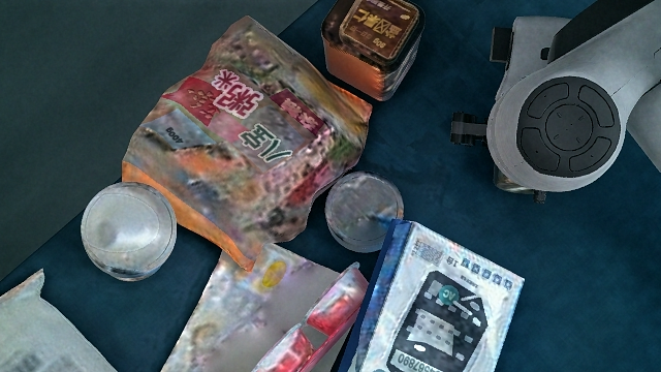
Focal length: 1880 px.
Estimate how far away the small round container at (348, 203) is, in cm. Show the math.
True size ~ 6.7 cm
Opposite edges: (338, 241), (386, 177)
Size in the image = sqrt((386 - 338)**2 + (241 - 177)**2) = 80 px
Distance = focal length * true size / size in the image = 1880 * 6.7 / 80 = 157.4 cm
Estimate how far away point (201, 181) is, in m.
1.58
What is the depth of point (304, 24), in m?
1.65
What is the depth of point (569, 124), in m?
1.27
